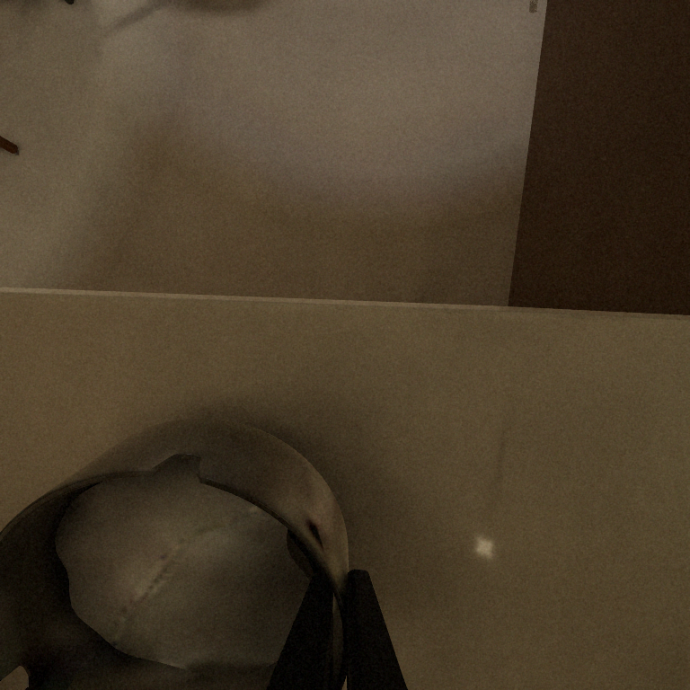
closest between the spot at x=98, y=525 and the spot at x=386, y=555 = spot at x=98, y=525
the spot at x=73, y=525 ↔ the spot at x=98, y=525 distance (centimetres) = 0.6
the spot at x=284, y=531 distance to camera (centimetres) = 9.4
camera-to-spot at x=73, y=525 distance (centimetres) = 9.3
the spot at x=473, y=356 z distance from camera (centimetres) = 12.1
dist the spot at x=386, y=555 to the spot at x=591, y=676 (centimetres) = 10.0
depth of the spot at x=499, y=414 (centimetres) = 12.5
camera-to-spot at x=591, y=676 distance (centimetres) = 14.4
